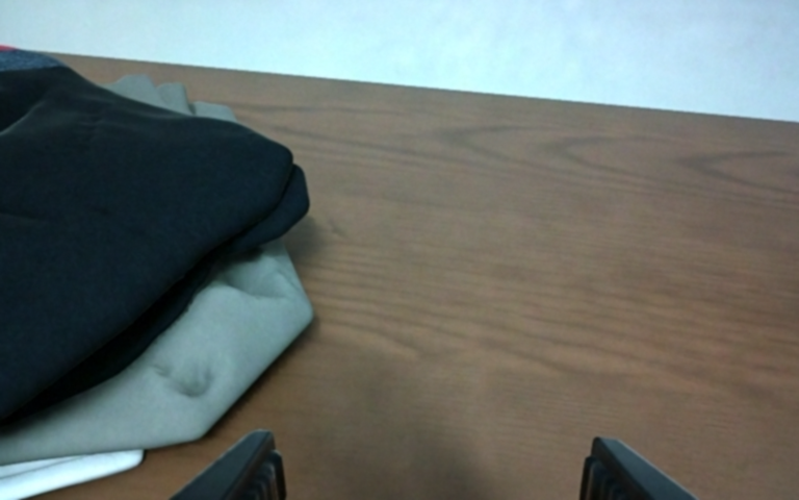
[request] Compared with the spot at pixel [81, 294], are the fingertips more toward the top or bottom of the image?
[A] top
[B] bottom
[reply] [B] bottom
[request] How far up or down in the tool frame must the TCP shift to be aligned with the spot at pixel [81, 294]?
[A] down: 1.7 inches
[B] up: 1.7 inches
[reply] [A] down: 1.7 inches
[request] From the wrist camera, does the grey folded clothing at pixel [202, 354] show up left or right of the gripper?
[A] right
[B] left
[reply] [B] left
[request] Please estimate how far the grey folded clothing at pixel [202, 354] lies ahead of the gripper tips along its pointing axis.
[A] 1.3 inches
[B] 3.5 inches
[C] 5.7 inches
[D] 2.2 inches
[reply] [C] 5.7 inches
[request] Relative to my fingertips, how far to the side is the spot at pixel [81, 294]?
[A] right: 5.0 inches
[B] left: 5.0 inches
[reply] [B] left: 5.0 inches
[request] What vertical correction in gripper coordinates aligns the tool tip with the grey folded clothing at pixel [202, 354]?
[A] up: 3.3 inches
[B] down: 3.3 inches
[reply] [B] down: 3.3 inches
